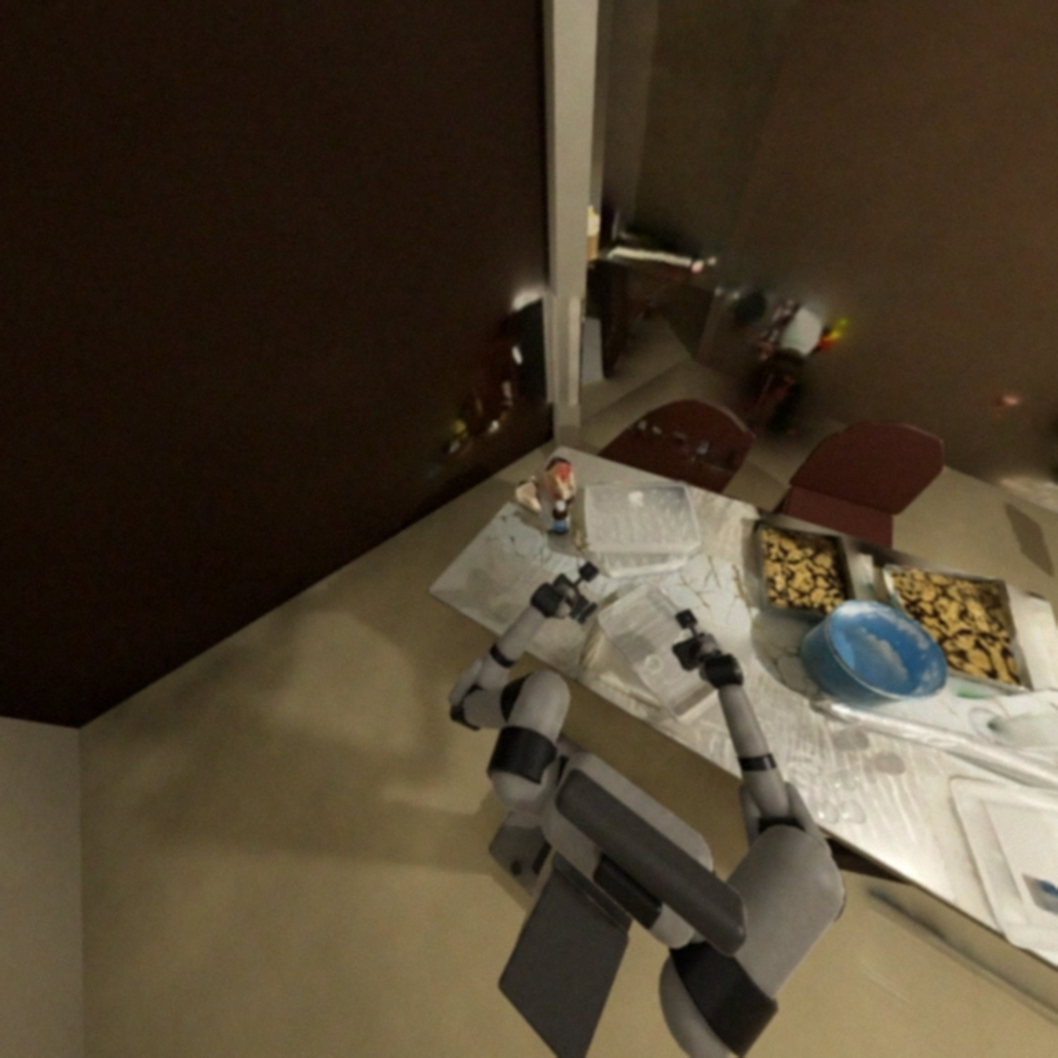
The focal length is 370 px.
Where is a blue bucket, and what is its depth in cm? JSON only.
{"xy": [897, 650], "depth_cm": 100.2}
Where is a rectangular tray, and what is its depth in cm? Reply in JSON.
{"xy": [984, 638], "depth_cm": 104.4}
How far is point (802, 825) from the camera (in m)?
0.614
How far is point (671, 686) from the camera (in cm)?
104.6
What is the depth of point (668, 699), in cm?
102.7
